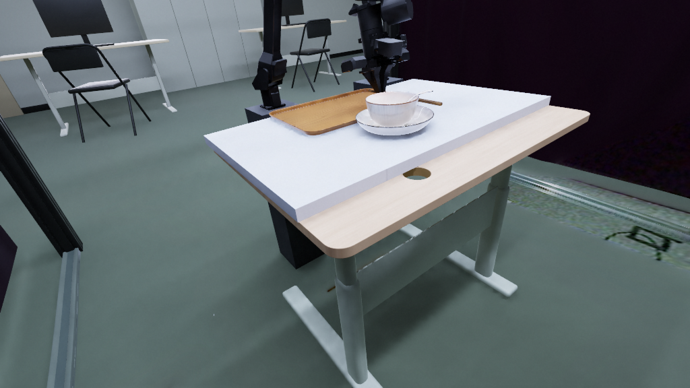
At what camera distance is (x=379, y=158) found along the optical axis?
594mm

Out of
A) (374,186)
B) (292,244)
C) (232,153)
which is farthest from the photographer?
(292,244)

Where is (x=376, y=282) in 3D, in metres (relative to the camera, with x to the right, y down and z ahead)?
(0.073, 0.208, 0.736)

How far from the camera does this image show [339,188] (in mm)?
508

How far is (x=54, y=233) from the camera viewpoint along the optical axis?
138.1 centimetres

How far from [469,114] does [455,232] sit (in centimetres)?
32.2

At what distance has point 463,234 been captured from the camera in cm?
91.6

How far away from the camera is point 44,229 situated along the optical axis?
1.35m

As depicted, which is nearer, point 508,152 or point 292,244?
point 508,152

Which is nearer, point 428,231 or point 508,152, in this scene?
point 508,152

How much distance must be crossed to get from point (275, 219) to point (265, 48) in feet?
2.02

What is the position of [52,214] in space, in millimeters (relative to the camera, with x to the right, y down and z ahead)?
(-1265, 89, 1356)

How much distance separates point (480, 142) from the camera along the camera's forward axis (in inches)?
26.85

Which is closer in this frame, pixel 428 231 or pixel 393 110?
pixel 393 110

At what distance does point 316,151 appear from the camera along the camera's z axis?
65.0 centimetres

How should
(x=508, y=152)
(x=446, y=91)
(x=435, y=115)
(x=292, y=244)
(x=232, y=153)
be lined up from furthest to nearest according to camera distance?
(x=292, y=244)
(x=446, y=91)
(x=435, y=115)
(x=232, y=153)
(x=508, y=152)

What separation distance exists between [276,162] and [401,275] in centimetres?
42.3

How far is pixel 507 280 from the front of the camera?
1087 mm

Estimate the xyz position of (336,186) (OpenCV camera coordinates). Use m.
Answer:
(-0.014, -0.012, 0.513)

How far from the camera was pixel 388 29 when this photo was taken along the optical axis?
6.913ft

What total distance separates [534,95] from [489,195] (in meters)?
0.30

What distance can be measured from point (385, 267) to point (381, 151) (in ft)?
0.92

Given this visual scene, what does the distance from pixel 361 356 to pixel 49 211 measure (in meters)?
1.46
